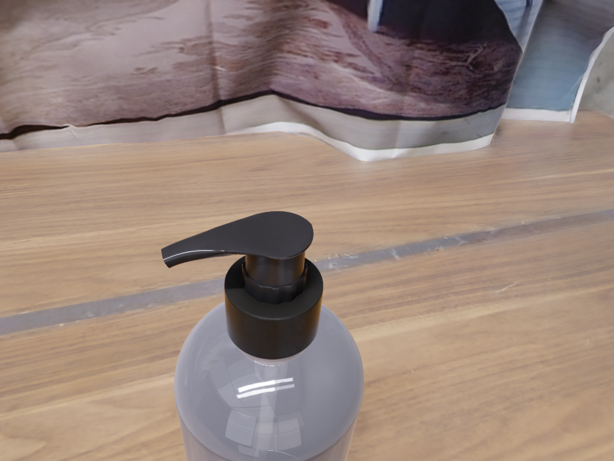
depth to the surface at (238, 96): 57 centimetres.
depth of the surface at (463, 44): 49 centimetres.
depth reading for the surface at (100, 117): 53 centimetres.
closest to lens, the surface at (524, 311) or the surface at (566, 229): The surface at (524, 311).
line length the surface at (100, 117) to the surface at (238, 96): 17 centimetres.
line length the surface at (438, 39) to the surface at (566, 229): 24 centimetres.
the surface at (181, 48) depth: 50 centimetres.
